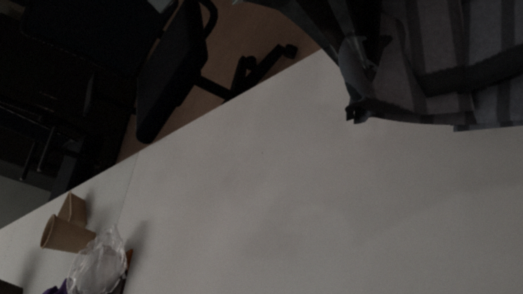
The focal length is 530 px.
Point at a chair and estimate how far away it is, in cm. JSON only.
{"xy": [153, 107], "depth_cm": 208.7}
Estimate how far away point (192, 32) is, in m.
2.039
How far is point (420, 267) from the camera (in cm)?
40.1
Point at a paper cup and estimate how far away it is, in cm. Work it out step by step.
Position in the image: (76, 239)
Edges: (61, 251), (73, 224)
Apparent span = √((73 − 61)² + (251 − 224)²) = 30 px
True span ≈ 6.1 cm
Depth = focal length × true span ÷ apparent span = 530 × 6.1 ÷ 30 = 107.8 cm
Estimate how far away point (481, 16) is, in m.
0.321
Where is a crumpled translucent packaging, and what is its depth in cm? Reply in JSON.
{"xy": [84, 272], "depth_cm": 86.8}
